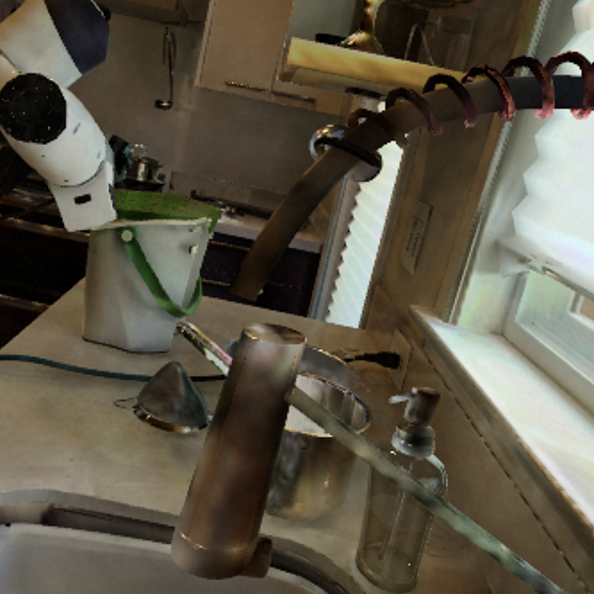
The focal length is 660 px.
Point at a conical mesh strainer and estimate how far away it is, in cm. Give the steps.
Pixel: (170, 398)
Edges: (148, 381), (203, 428)
Size in pixels = √((203 - 148)² + (428 - 381)²) = 72 px
Real size ≈ 9.4 cm
Distance = focal length × real size / size in pixels = 660 × 9.4 / 72 = 86.2 cm
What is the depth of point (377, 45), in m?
1.028
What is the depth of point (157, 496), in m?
0.696
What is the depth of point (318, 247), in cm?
256.6
